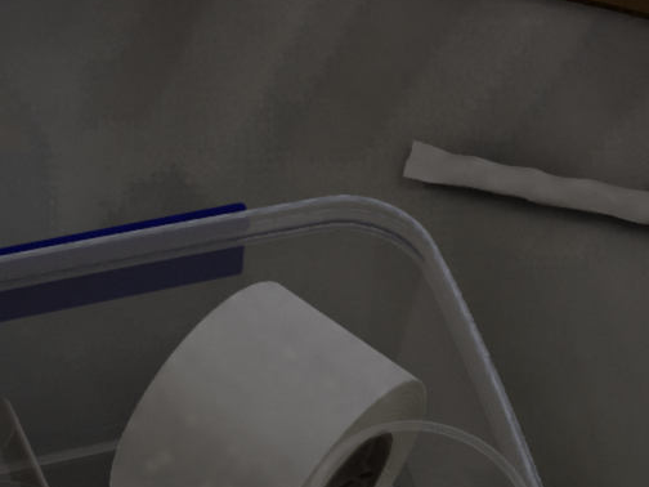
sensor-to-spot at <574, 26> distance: 588 mm
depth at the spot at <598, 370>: 512 mm
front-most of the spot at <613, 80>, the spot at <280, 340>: the spot at <280, 340>
